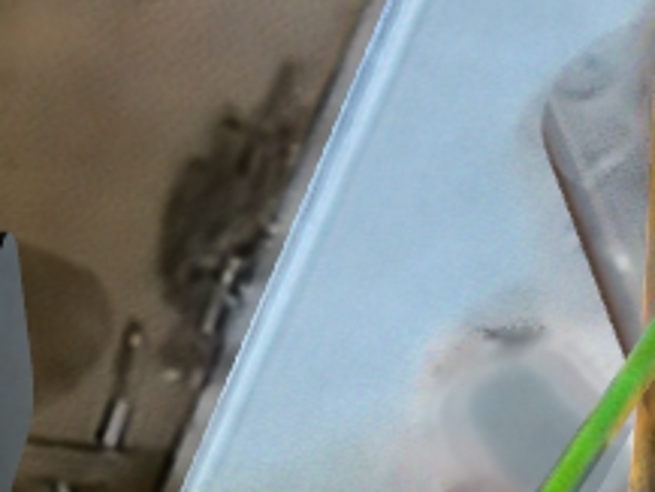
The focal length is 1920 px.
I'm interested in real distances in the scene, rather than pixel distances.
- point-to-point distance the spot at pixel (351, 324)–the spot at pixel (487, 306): 3.4 cm.
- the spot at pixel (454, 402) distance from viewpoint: 48.8 cm.
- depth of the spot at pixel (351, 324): 46.4 cm.
